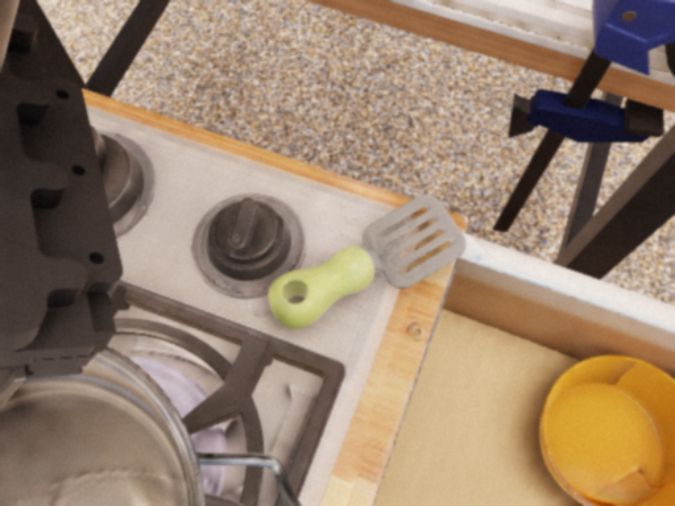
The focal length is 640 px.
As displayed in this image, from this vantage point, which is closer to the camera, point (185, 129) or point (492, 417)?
point (185, 129)

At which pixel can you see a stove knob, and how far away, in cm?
(237, 247), 25.4 cm

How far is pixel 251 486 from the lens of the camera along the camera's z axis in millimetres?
228

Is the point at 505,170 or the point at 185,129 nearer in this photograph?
the point at 185,129

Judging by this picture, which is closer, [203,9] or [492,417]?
[492,417]

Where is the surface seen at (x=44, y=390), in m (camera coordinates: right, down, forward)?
(-0.085, 0.040, 0.185)

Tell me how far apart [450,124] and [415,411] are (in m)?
0.66

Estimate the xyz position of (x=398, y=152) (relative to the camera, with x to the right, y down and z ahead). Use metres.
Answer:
(0.089, -0.146, 0.923)

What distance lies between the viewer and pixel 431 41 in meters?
1.00

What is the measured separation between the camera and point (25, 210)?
0.336 ft

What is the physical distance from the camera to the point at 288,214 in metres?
0.28

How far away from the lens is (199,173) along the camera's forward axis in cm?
29.2

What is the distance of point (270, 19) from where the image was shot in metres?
1.01

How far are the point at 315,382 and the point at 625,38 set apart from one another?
0.21 m

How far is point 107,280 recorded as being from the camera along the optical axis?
110mm

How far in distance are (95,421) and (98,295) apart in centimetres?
8.5

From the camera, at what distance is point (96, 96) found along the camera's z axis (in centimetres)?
32.2

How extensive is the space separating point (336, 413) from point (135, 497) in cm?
9.5
